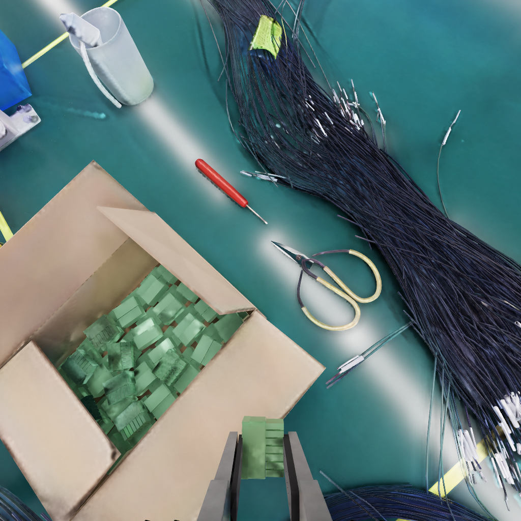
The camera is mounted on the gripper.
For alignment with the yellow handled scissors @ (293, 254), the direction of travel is right.
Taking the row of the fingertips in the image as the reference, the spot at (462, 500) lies below it.
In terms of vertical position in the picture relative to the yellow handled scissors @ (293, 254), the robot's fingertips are further down.
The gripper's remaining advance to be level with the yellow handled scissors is 6 inches.
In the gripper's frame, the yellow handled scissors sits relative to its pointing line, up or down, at 4 inches up.
